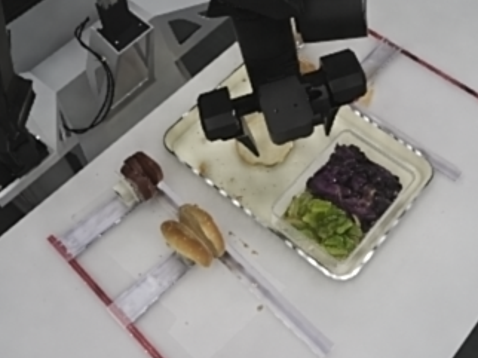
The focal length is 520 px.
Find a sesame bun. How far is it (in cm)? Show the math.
Location: (175, 229)
Opposite edges: (164, 221), (209, 267)
Size in pixels = sqrt((209 - 164)^2 + (267 - 221)^2) = 64 px
Physical size ≈ 8.8 cm
Distance = focal length * physical size / size in pixels = 520 * 8.8 / 64 = 71.5 cm
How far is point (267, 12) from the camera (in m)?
0.454
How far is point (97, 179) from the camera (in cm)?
81.3
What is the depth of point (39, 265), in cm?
74.8
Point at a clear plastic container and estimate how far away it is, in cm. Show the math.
Location: (406, 168)
Opposite edges: (299, 246), (380, 147)
Size in pixels = sqrt((380 - 299)^2 + (246 - 147)^2) = 128 px
Physical size ≈ 19.8 cm
Distance = focal length * physical size / size in pixels = 520 * 19.8 / 128 = 80.4 cm
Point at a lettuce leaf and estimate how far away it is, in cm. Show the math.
Location: (328, 222)
Opposite edges: (309, 203), (342, 233)
Size in pixels = sqrt((342 - 309)^2 + (233 - 203)^2) = 45 px
Physical size ≈ 6.2 cm
Distance = focal length * physical size / size in pixels = 520 * 6.2 / 45 = 71.6 cm
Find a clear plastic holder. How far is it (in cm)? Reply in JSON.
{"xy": [126, 306], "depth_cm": 71.7}
